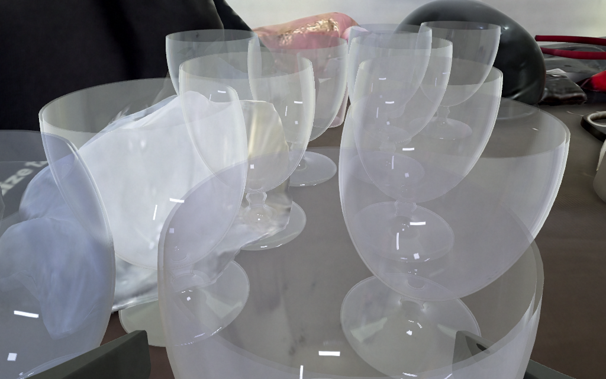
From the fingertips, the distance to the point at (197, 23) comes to 31.8 centimeters.
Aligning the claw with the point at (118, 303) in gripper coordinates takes 9.2 centimeters to the left and 3.1 centimeters down.
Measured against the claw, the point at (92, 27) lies left.
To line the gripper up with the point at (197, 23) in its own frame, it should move 9.5 centimeters to the left and 12.8 centimeters up.
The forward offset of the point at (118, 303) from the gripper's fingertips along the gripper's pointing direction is 7.3 centimeters.
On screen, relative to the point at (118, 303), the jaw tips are lower.
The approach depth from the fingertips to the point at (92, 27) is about 23.1 centimeters.
